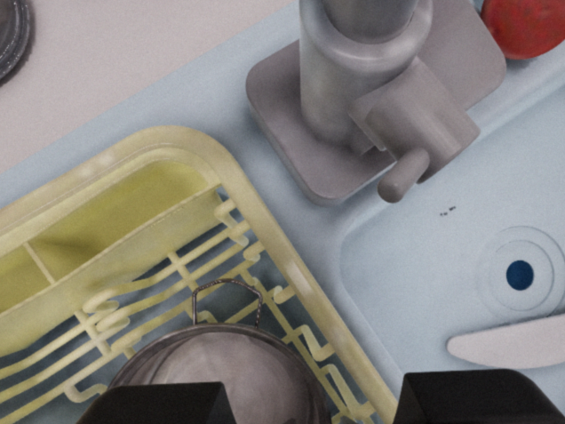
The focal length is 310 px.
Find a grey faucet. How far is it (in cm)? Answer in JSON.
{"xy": [394, 84], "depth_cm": 6.5}
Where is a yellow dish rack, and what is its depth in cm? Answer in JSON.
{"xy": [51, 272], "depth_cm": 10.4}
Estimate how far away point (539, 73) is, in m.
0.126
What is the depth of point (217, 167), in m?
0.107
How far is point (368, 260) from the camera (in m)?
0.179
